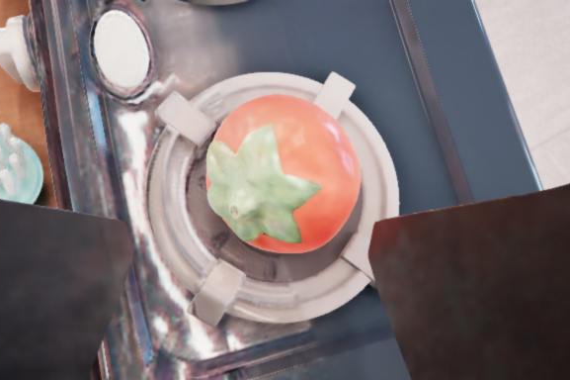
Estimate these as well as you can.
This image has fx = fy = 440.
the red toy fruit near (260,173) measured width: 3.7 centimeters
